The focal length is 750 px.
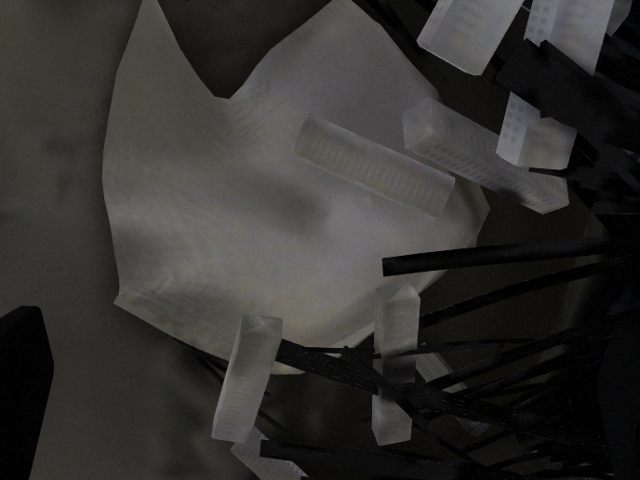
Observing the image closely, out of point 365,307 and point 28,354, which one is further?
point 365,307

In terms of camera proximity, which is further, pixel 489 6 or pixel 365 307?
pixel 365 307

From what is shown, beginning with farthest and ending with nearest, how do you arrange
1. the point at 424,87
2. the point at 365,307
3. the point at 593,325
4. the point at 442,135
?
the point at 424,87 → the point at 365,307 → the point at 593,325 → the point at 442,135

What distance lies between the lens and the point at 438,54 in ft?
0.260

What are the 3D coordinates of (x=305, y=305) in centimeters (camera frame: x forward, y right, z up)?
(15.2, -0.3, -1.3)

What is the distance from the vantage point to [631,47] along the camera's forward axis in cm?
12.7

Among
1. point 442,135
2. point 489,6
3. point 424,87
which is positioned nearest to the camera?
point 489,6

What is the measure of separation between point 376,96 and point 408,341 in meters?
0.062

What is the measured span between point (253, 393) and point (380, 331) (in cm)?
2.7

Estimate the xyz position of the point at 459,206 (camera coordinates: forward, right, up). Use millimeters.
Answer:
(168, 31, 8)

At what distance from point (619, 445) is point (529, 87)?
0.060m

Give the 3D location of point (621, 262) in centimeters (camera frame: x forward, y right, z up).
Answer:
(13.5, 5.4, -0.4)

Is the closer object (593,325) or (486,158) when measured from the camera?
(486,158)

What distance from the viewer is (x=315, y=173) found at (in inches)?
6.19

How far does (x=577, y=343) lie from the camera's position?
0.138m

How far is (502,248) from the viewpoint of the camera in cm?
12.7

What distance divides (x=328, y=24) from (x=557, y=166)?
0.301 ft

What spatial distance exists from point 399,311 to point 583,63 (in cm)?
5.0

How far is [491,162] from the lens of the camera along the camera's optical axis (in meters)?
0.108

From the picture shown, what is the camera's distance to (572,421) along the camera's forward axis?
5.63 inches

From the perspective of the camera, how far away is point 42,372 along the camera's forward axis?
0.384 feet

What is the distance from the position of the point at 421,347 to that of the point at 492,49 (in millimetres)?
66

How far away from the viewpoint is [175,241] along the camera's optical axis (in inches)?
6.17
